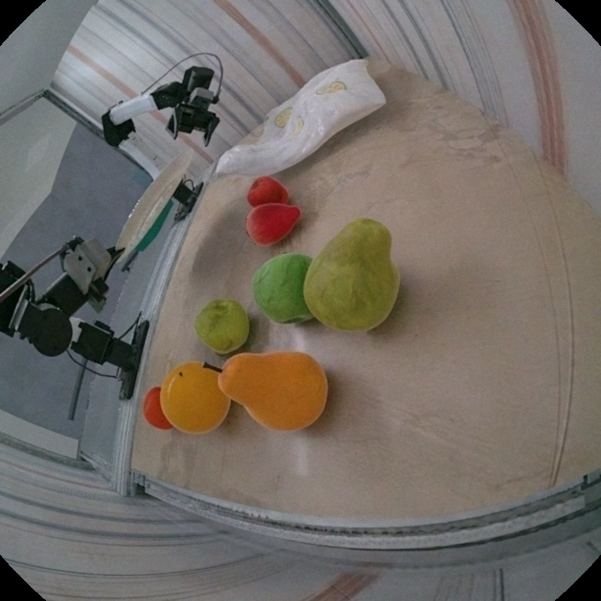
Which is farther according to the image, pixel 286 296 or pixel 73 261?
pixel 73 261

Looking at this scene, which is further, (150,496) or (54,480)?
(150,496)

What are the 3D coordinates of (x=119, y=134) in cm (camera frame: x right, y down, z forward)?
(-55.1, -50.3, 58.7)

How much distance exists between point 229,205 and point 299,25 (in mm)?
755

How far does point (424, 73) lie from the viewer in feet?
1.13

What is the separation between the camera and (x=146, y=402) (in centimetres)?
30.8

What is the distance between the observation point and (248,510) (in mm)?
215

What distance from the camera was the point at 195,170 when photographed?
1.10m

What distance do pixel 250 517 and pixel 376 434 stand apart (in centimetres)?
17.6

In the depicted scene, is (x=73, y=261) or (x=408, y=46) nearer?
(x=73, y=261)

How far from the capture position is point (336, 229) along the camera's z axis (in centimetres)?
30.7

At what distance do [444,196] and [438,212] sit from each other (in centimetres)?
2.3

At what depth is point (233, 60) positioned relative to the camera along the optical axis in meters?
0.70

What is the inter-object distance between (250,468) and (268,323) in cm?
15.9

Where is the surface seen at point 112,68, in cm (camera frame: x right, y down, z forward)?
(-76.3, -94.0, 61.4)

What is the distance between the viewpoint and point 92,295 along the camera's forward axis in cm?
30.0

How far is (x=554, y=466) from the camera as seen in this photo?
3.45 inches
